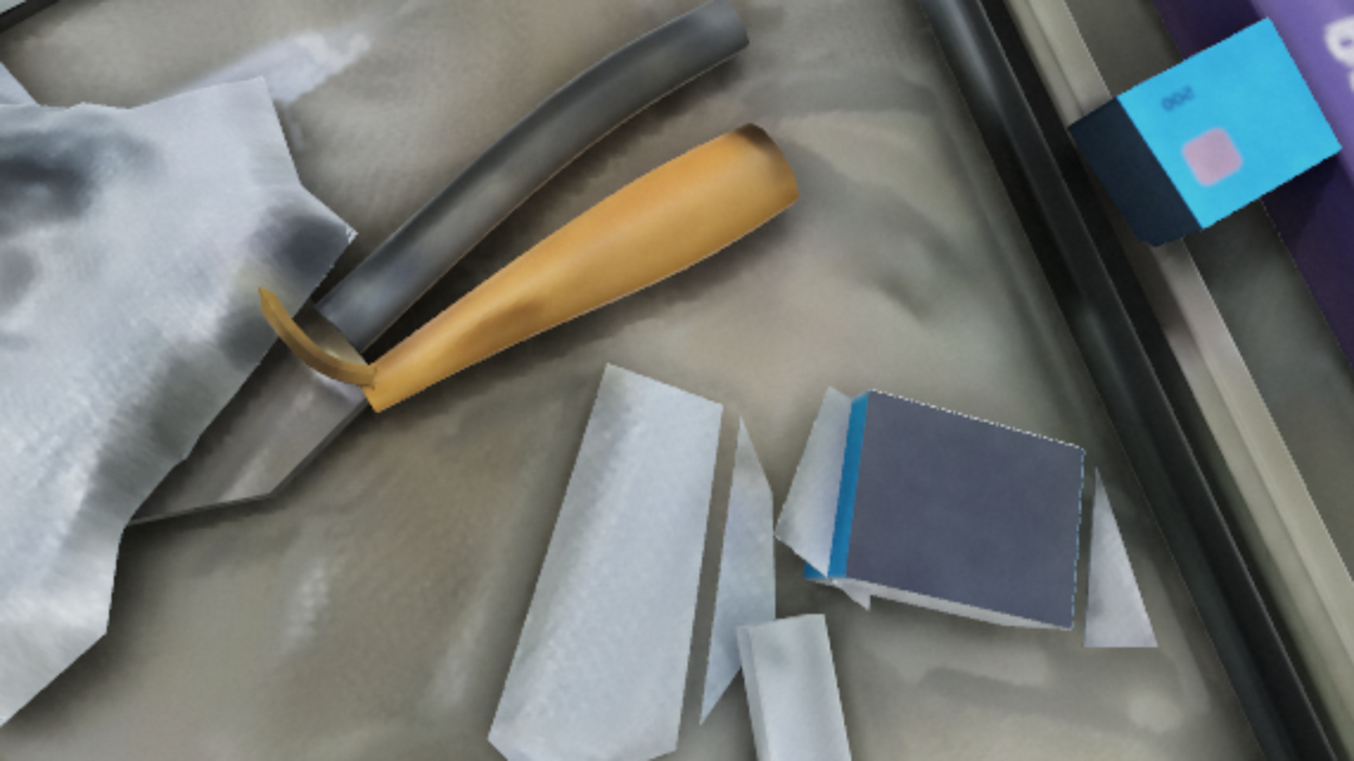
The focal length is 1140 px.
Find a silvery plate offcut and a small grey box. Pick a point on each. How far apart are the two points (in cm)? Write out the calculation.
Silvery plate offcut: at (622, 693), depth ~ 25.9 cm
Small grey box: at (909, 484), depth ~ 24.9 cm
Difference in the image plane ~ 8.0 cm
Depth difference = 25.9 - 24.9 = 1.0 cm
Distance = sqrt(difference in the image plane**2 + depth difference**2) = sqrt(8.0**2 + 1.0**2) = 8.1 cm
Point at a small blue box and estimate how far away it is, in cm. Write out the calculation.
Pixel: (1193, 176)
Edges: (1107, 191), (1303, 82)
Apparent span = sqrt((1303 - 1107)**2 + (191 - 82)**2) = 224 px
Physical span ~ 5.4 cm
Depth = focal length * physical span / apparent span = 1140 * 5.4 / 224 = 27.5 cm
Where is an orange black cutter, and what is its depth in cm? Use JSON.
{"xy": [693, 224], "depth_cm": 27.5}
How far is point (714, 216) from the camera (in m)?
0.276
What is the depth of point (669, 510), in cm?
27.2
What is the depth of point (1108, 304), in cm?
28.7
